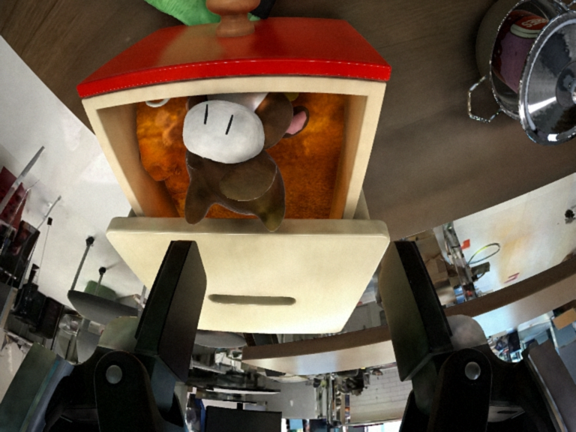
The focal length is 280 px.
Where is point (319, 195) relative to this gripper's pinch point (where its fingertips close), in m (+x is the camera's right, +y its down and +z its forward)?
(0.016, -0.023, 0.066)

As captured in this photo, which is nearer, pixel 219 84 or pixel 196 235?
pixel 219 84

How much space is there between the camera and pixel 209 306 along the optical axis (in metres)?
0.19

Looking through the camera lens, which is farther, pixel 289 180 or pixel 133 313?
pixel 133 313

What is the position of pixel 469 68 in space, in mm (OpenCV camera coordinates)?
(134, -108, 154)

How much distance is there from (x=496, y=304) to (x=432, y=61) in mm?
195

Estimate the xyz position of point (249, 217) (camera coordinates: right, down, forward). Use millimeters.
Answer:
(-24, 1, 170)

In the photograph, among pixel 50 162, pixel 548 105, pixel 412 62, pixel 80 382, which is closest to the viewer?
pixel 80 382

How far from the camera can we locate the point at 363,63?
0.251 feet

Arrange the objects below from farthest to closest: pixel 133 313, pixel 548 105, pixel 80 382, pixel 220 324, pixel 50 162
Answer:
pixel 133 313
pixel 50 162
pixel 220 324
pixel 548 105
pixel 80 382

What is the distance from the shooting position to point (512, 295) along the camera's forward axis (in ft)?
0.56

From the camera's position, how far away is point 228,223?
0.13 metres

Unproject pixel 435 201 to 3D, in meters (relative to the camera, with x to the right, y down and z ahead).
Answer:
(0.155, -0.015, 0.264)

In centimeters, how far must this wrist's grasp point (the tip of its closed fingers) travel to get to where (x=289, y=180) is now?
6.4

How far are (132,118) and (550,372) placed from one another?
0.570 ft

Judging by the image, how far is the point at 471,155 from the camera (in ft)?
0.71

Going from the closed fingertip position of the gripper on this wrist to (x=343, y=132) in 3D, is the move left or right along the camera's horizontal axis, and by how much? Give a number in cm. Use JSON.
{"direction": "right", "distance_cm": 2.5}

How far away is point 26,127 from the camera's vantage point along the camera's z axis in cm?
89.9

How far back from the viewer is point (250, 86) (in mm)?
83

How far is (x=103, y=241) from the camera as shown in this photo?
162.3cm

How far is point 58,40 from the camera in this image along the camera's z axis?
0.13 meters

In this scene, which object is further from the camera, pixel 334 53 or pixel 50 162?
pixel 50 162

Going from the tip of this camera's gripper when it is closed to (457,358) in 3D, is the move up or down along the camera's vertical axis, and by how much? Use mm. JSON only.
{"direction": "down", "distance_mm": 18}

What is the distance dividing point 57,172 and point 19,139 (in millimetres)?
308

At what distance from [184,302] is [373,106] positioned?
86mm

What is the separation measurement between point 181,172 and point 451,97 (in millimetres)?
197

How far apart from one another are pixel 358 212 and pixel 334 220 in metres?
0.02
